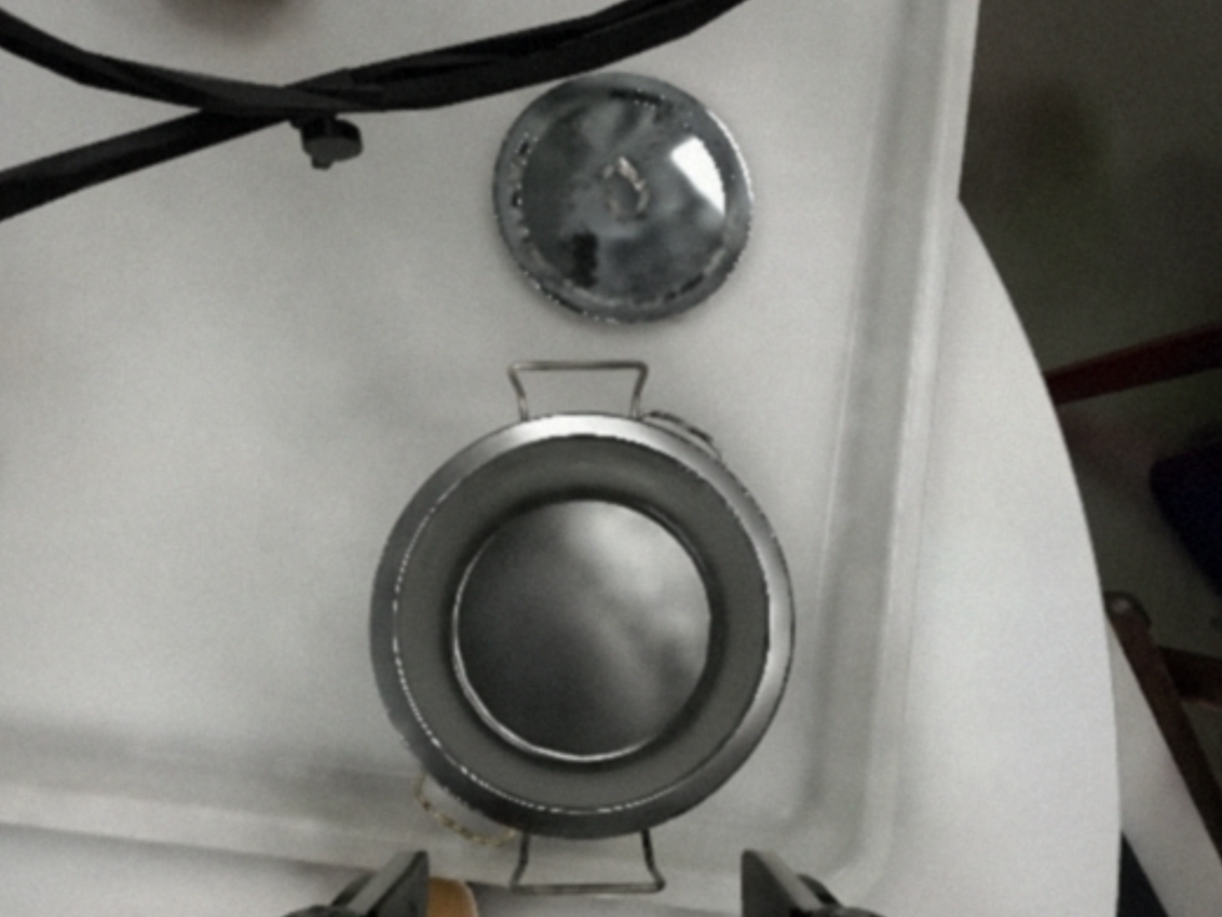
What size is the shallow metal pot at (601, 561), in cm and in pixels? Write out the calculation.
Real span ~ 9.9 cm
Edges: (464, 804), (699, 448)
Apparent span = sqrt((699 - 464)**2 + (804 - 448)**2) = 427 px
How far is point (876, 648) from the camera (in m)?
0.240
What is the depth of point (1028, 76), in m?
1.136
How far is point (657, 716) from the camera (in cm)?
19.9
